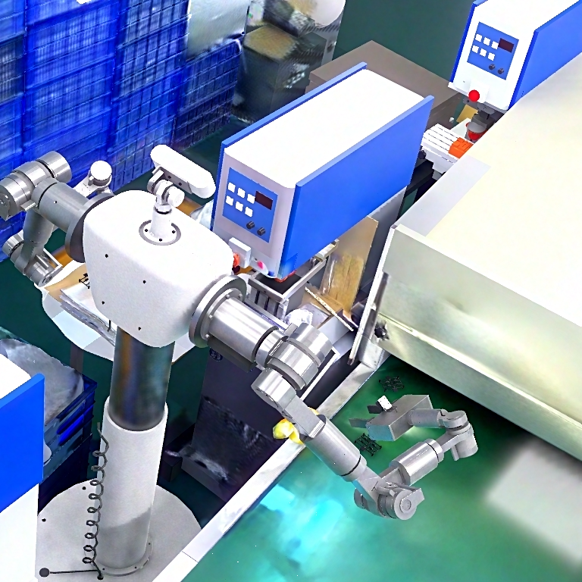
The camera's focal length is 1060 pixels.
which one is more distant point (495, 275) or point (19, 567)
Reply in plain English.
Point (495, 275) is the more distant one.
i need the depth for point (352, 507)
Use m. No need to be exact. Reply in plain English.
Approximately 2.7 metres.
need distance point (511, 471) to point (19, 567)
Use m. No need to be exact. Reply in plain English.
Around 1.4 metres.
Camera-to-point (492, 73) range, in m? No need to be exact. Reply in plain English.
Its depth is about 3.4 metres.
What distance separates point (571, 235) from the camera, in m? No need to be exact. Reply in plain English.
The camera is 3.0 metres from point (571, 235).
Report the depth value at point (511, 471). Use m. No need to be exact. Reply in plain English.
I'd say 2.9 metres.
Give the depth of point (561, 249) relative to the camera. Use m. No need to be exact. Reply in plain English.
I'd estimate 2.9 metres.
